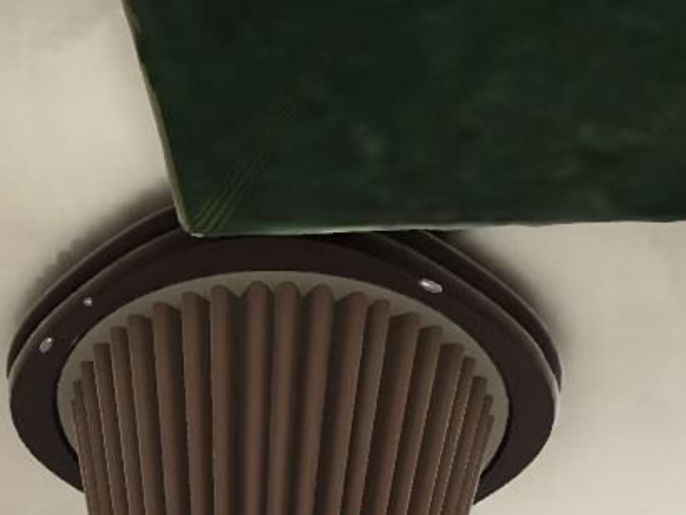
distance camera the point at 472,390 -> 24.2 cm
Report the point-to-point distance between the point at 348,458 and the point at 583,271. -> 5.4 cm
Is the point at 583,271 out past 10 cm from the camera? -> yep
How far from the camera would you say the point at 370,61 is? -> 18.0 cm
Does the point at 532,512 or the point at 348,458 sit farther from the camera? -> the point at 532,512
